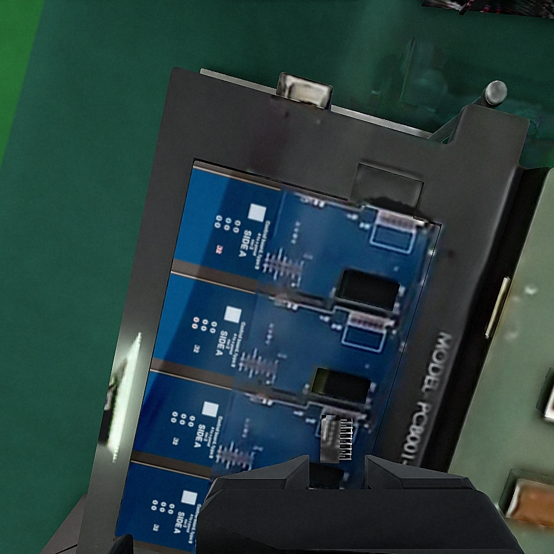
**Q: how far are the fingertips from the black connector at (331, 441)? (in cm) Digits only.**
1.7

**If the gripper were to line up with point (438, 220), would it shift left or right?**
right

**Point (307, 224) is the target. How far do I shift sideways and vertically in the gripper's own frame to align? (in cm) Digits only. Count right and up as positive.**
[-1.2, 10.2]

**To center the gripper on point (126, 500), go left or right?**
left

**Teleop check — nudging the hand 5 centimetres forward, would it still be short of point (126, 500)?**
No

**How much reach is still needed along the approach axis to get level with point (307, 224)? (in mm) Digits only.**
12

